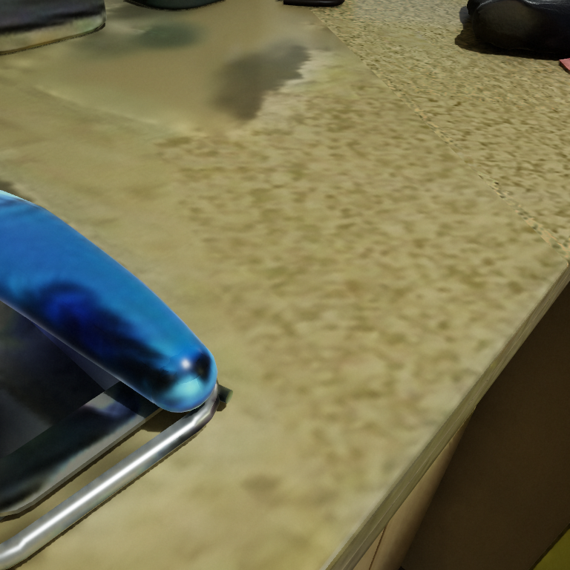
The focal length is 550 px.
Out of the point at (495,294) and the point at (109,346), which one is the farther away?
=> the point at (495,294)
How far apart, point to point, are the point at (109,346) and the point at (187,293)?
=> around 6.5 cm
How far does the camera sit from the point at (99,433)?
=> around 17.5 cm
